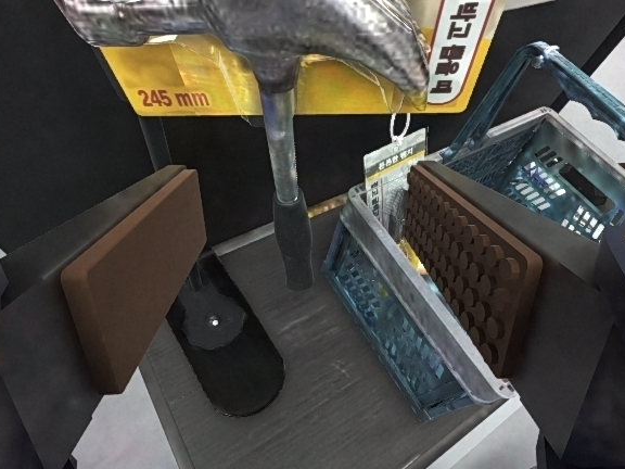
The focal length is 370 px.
Input: What's the depth to the point at [49, 89] in inches? Answer in JSON.
Output: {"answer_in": 8.3}
Input: Is the blue grey basket near [586, 154] or the point at [460, 37] the nearer one? Answer in JSON.
Output: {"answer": "point at [460, 37]"}
Input: Does the point at [107, 144] lie farther from the camera than the point at [613, 46]? Answer in JSON.
Output: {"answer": false}
Input: What's the camera's distance to the point at [201, 318] in inches? Answer in JSON.
Output: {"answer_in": 15.3}
